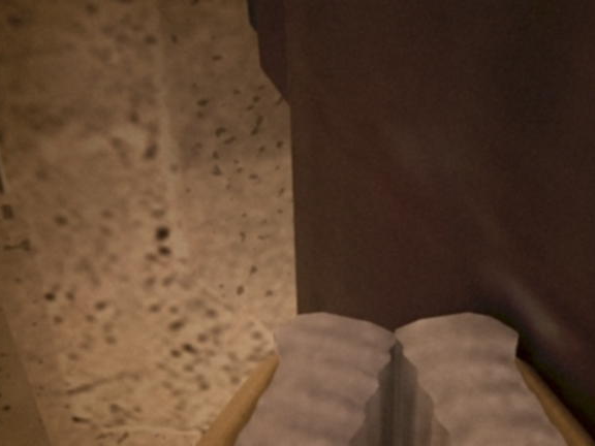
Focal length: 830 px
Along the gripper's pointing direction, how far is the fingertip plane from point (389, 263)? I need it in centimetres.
About 3 centimeters, forward only.

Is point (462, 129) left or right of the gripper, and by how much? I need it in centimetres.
I'd say 1 centimeter right.

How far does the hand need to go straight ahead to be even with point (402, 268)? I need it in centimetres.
2 centimeters forward.

